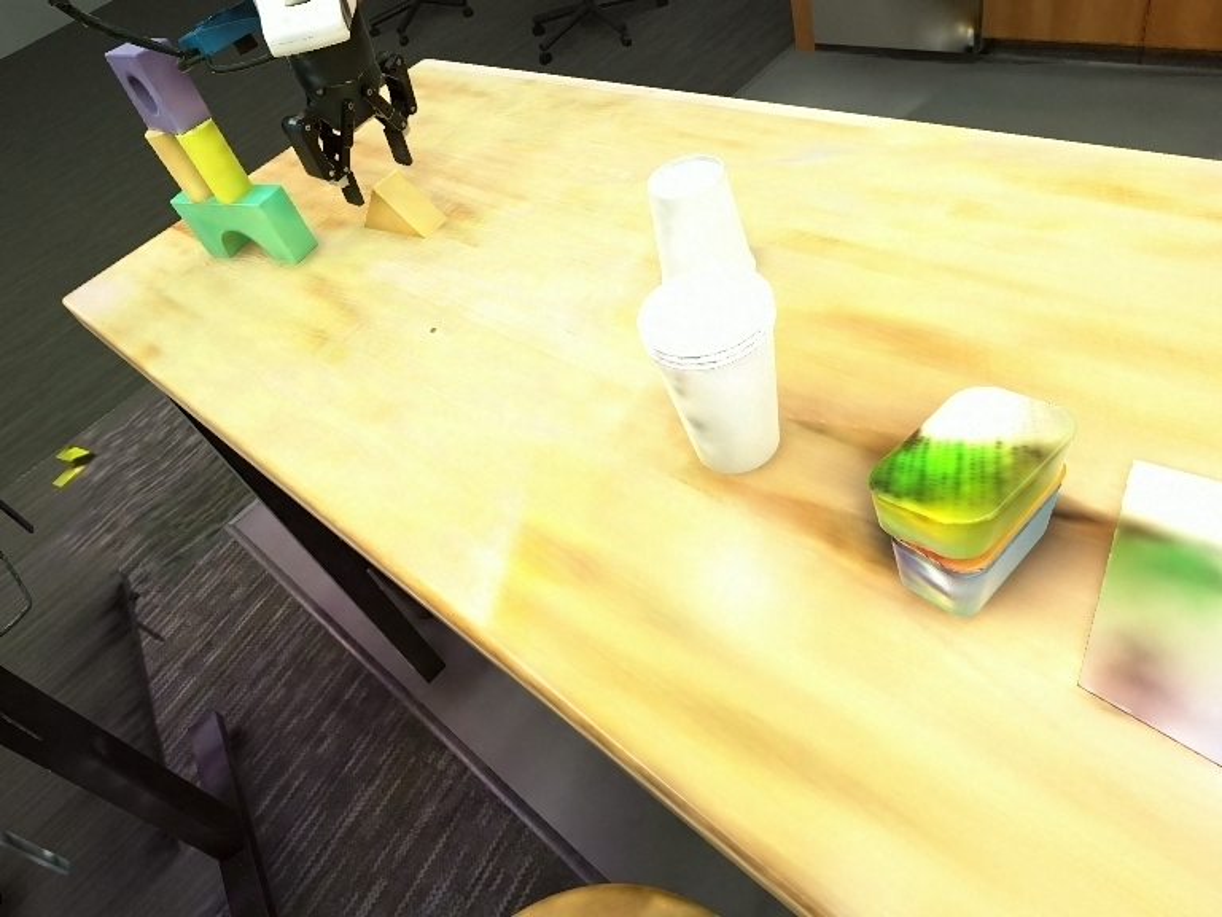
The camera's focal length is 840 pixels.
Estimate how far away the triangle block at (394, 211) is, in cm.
82.8
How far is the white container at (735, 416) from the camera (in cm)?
52.7
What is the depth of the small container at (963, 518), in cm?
39.8
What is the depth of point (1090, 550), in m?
0.433
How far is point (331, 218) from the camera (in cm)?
94.8
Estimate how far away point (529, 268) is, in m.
0.764
